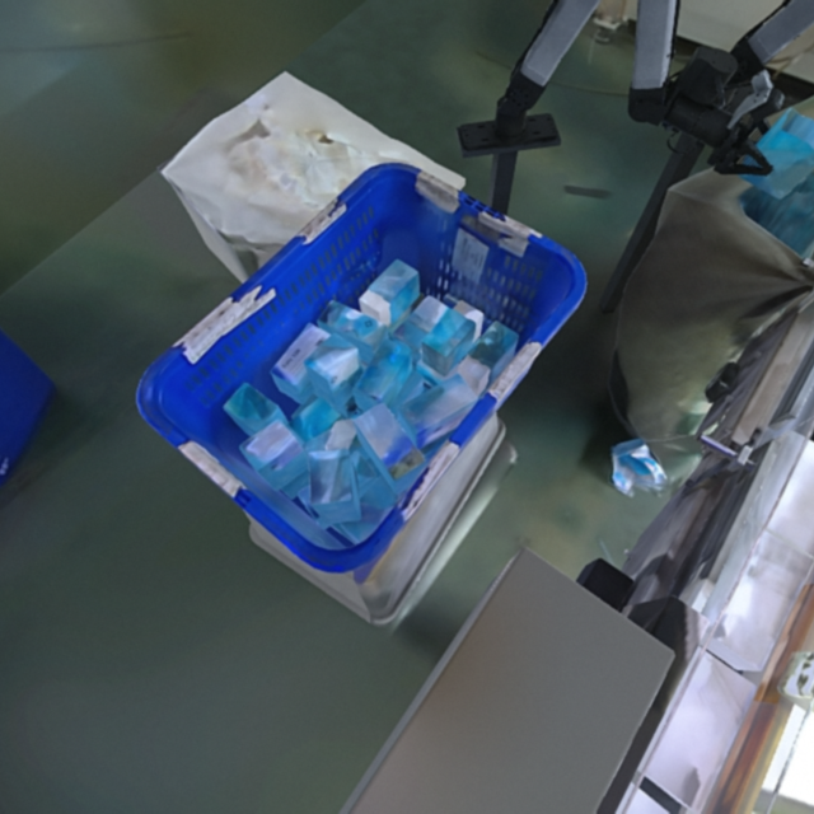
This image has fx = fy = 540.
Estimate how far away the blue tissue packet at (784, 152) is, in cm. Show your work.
Actual size ≈ 10.5 cm
Opposite edges: (760, 138), (813, 169)
Size in pixels = √((813 - 760)² + (169 - 138)²) = 61 px
Distance = focal length · actual size / size in pixels = 540 · 10.5 / 61 = 93.0 cm
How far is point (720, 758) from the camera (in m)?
0.57
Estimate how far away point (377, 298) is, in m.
1.18
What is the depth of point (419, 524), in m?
1.29
